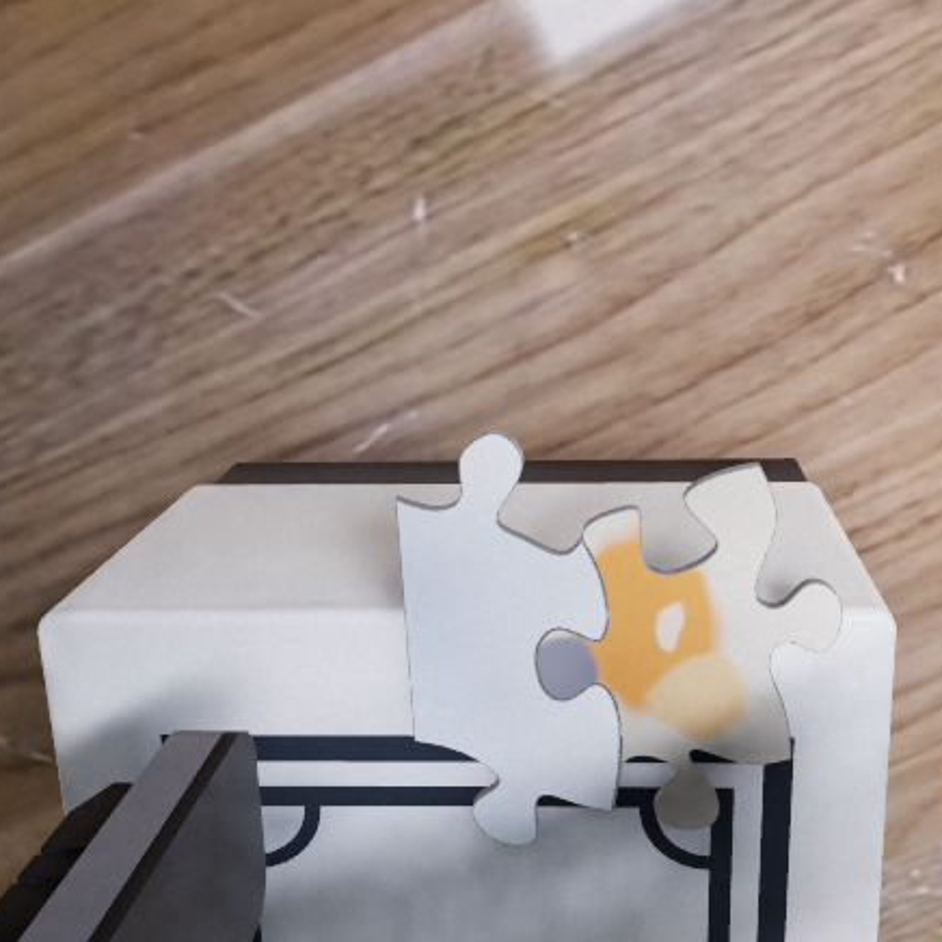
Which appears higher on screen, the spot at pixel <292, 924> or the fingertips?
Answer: The fingertips are higher in the 2D image.
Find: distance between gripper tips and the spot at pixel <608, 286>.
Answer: The fingertips are 127 mm from the spot at pixel <608, 286>.
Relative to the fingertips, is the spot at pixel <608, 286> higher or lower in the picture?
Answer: In the picture, the spot at pixel <608, 286> appears higher than the fingertips.
